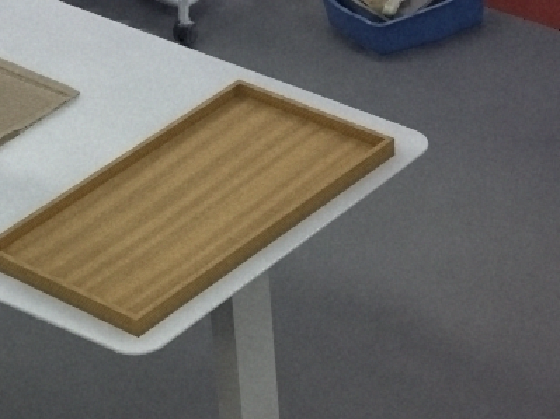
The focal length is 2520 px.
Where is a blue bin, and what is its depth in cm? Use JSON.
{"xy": [404, 31], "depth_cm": 497.8}
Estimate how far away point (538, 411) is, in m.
4.002
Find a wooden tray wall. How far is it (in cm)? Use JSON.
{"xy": [310, 201], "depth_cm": 308.3}
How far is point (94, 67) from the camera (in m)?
3.443
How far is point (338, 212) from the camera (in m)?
3.092
